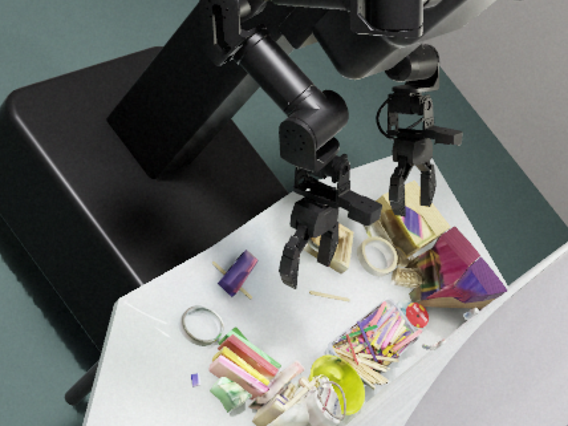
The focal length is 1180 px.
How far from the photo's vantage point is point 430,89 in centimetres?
258.4

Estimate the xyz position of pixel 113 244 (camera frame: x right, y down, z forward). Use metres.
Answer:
(-0.354, 0.066, 2.479)

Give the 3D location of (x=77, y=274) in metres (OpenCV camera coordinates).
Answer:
(-0.440, 0.130, 2.553)

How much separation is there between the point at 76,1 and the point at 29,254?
97.9 cm

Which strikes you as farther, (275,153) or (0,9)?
(275,153)

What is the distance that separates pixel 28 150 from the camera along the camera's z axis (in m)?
2.520

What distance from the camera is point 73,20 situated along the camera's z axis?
3.281m

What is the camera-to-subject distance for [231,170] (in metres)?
2.813

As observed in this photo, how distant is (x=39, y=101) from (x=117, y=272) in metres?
0.422

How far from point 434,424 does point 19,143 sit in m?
1.209

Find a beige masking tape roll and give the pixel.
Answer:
[392, 263]

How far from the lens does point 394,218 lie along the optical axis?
276.8 centimetres

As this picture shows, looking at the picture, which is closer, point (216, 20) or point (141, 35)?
point (216, 20)

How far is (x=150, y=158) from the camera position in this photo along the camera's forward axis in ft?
8.605

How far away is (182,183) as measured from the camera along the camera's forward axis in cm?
269.4

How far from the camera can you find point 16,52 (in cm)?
308.8

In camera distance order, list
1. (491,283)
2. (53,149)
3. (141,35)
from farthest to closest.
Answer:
(141,35) → (491,283) → (53,149)

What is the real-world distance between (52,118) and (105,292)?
39.6cm
